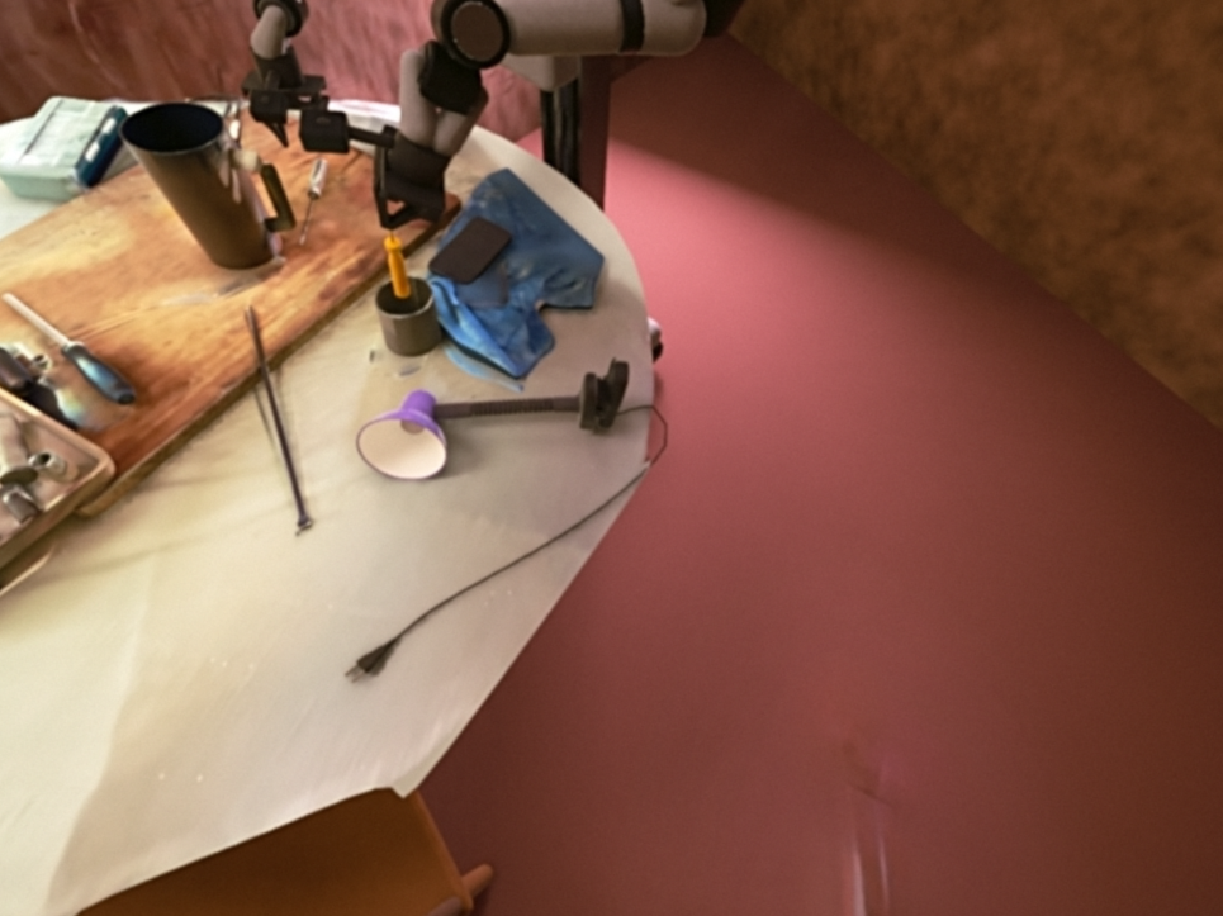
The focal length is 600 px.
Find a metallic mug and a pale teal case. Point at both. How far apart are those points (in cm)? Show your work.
Metallic mug: pixel (238, 229), depth ≈ 85.5 cm
Pale teal case: pixel (34, 167), depth ≈ 91.2 cm
Offset in the image plane ≈ 37.1 cm
Depth offset = 91.2 - 85.5 = 5.7 cm
Total distance = sqrt(offset in the image plane^2 + depth offset^2) = sqrt(37.1^2 + 5.7^2) = 37.5 cm
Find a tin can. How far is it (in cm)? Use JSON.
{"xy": [401, 330], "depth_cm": 85.8}
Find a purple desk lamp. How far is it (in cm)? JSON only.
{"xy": [392, 436], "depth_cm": 80.9}
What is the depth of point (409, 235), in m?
1.00
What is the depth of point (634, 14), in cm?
61.8
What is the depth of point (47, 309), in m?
0.82
